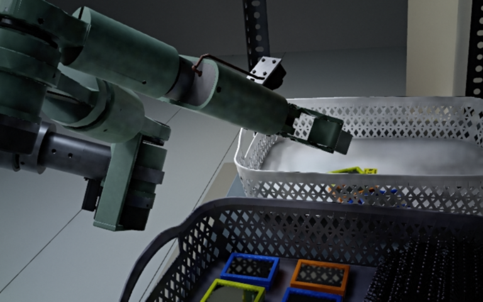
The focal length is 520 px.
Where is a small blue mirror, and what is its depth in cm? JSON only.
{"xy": [244, 265], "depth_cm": 53.2}
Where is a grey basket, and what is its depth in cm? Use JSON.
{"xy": [422, 216], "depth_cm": 49.9}
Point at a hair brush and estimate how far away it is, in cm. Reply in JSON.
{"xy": [460, 291], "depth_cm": 41.3}
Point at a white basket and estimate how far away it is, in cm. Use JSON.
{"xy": [295, 175], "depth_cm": 59.3}
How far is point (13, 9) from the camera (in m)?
0.332
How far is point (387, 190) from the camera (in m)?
0.577
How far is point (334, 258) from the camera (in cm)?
53.8
